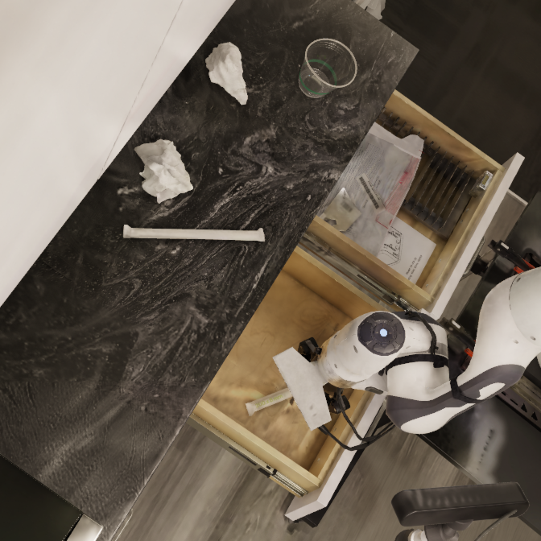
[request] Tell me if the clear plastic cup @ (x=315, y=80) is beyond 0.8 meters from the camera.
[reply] yes
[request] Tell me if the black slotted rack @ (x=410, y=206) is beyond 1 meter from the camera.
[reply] yes
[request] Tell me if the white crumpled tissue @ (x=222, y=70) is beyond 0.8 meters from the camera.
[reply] yes
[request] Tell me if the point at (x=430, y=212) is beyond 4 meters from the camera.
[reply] no
